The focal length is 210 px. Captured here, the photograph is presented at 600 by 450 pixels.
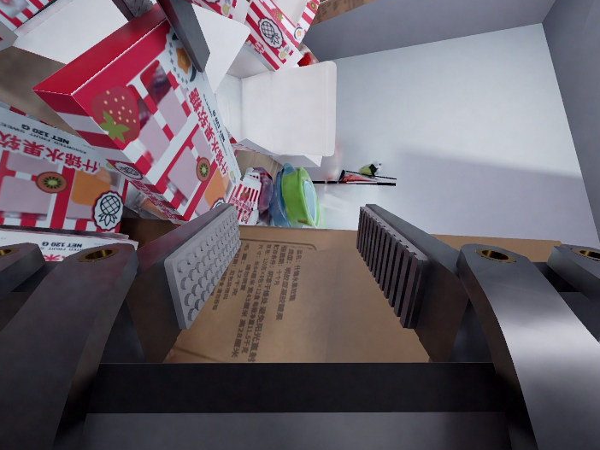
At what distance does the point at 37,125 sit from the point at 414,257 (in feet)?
1.405

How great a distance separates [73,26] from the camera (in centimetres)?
27.8

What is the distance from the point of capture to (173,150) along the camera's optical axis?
0.189 m

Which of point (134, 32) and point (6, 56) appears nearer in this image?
point (134, 32)

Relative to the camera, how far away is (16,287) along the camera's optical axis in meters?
0.039

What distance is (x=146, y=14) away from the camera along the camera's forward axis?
0.162 m

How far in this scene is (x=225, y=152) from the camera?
282mm

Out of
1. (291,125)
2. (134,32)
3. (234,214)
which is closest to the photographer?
(234,214)

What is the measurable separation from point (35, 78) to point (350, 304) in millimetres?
619

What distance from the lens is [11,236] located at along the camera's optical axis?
25.3cm

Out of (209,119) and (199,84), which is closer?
(199,84)

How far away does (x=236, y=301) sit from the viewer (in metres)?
0.315

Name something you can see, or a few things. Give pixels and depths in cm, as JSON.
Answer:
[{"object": "green basin", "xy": [297, 178], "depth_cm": 82.2}, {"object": "purple container", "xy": [257, 182], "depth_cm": 86.0}, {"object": "snack box", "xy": [173, 134], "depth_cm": 18.7}]

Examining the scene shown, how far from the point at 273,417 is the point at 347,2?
3.420 ft

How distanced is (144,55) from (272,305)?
0.285 meters

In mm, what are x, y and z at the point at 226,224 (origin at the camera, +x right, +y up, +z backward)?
(-30, 0, -86)

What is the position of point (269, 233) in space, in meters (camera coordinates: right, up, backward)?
(-0.049, -0.015, -0.345)

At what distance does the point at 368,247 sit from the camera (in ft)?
0.288
